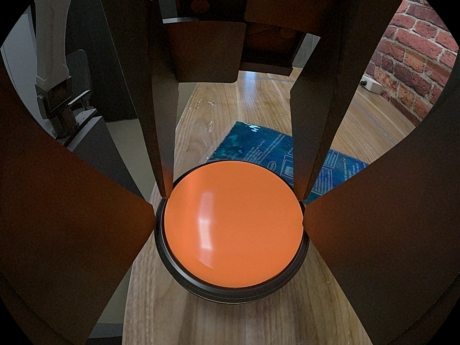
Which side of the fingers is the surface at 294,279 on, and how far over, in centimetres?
5.9 to the right
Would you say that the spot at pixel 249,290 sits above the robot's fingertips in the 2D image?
Nope
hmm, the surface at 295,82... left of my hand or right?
right
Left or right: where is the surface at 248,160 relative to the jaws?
right
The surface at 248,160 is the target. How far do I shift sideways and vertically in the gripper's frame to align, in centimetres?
2.4 to the right, 1.1 down
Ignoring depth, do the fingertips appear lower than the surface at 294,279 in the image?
Nope
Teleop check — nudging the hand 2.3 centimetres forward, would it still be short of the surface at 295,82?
Yep
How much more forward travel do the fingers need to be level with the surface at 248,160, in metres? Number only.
0.142
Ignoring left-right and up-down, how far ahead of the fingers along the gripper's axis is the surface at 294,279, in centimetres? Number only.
2.5
